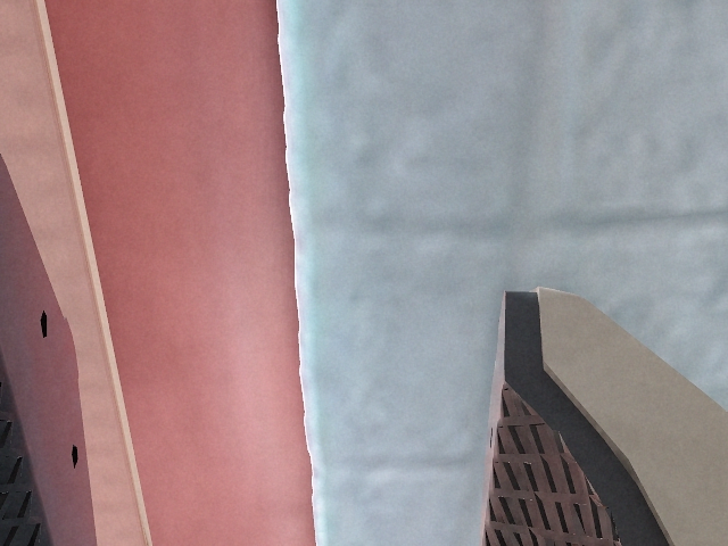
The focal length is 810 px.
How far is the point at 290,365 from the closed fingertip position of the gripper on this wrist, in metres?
0.025

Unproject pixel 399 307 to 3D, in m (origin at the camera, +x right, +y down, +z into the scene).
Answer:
(0.004, 0.004, 0.087)

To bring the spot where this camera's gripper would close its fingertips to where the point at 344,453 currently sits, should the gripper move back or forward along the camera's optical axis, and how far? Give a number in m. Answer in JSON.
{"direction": "forward", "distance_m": 0.025}

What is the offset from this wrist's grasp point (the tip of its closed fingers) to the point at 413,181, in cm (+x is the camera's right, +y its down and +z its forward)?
(1.2, -1.5, 0.7)

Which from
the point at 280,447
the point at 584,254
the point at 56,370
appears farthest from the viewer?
the point at 280,447

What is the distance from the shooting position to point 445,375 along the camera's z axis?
0.091m

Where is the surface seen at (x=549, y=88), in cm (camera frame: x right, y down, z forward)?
(1.7, -1.7, 7.4)

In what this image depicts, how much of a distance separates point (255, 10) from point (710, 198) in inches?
1.88

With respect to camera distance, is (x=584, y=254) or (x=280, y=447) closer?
(x=584, y=254)

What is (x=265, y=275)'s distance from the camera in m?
0.090

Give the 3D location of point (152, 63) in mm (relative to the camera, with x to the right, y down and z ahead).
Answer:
(-20, -20, 78)

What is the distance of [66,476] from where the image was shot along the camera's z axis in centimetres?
6.3

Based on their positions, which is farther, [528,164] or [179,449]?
[179,449]

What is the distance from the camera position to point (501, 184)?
7.9 centimetres

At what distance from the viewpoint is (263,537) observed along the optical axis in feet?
0.367

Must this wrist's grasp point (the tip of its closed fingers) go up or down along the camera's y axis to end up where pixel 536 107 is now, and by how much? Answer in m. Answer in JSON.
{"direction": "up", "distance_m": 0.021}

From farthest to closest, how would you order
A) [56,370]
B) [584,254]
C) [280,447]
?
[280,447] > [584,254] > [56,370]

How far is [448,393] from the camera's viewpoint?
0.092m

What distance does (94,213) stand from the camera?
87 millimetres

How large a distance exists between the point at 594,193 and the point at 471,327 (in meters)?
0.019

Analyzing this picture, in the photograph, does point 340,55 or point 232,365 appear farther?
point 232,365

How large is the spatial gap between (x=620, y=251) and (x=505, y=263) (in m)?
0.012

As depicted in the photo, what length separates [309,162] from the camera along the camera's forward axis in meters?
0.078

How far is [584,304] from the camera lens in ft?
0.189

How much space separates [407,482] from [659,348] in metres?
0.034

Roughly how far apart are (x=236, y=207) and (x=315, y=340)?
0.017 meters

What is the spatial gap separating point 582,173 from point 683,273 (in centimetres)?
1.6
